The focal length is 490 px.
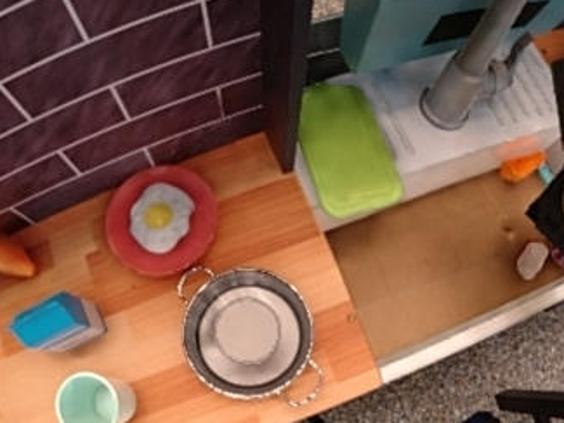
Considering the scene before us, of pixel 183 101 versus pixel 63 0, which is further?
pixel 183 101

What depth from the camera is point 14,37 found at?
0.706 feet

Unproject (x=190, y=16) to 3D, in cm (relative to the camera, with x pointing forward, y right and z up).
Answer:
(26.4, -5.1, 11.4)

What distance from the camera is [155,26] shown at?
10.23 inches

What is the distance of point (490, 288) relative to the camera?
1.609 ft

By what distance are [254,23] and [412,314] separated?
0.33 metres

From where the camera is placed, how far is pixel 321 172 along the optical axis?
41.4 centimetres

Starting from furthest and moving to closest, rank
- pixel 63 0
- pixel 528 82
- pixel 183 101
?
pixel 528 82 > pixel 183 101 > pixel 63 0

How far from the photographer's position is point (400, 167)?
0.43m

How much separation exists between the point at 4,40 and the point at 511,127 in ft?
1.43

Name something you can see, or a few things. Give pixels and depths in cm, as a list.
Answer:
- silver metal pot [257, 283]: 38.6 cm
- green tray [346, 169]: 41.5 cm
- red plate [183, 177]: 40.9 cm
- tap spout [502, 6]: 30.1 cm

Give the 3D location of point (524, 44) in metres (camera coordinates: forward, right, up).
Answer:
(0.367, 0.204, 0.149)

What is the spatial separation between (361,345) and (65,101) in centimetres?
28.5

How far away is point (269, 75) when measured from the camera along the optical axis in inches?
12.96

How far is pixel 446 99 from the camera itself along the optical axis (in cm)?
40.9

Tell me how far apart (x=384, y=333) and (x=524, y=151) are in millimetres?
266

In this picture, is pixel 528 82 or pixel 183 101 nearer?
pixel 183 101

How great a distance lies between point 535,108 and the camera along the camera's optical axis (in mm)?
460
